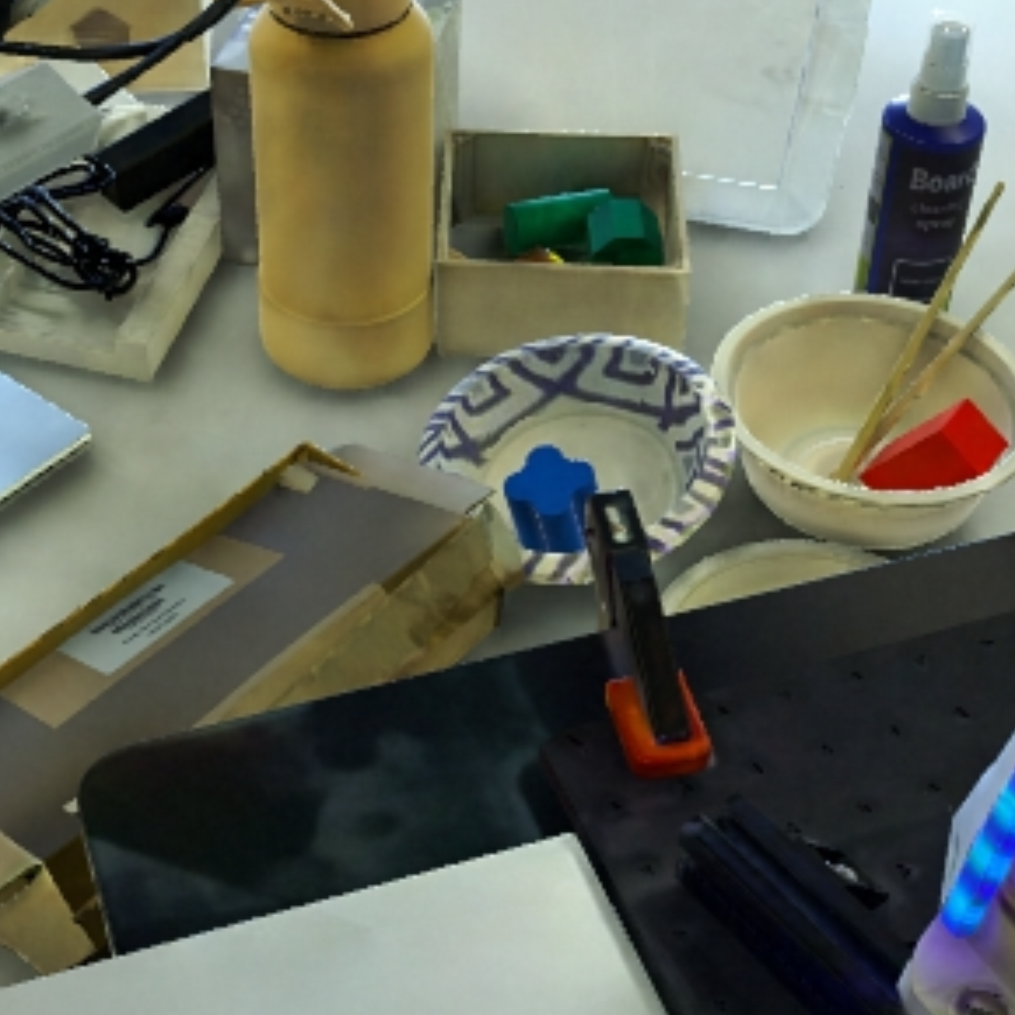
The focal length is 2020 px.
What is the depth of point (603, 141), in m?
1.14
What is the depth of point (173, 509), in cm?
99.7
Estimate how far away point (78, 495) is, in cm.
100.6
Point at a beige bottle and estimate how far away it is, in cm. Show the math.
Pixel: (351, 141)
Opposite edges: (256, 194), (433, 194)
Size in the image = 433 − 256 = 177 px
Actual size ≈ 8.9 cm
Distance from the camera = focal length × actual size / size in the image = 2020 × 8.9 / 177 = 101.6 cm
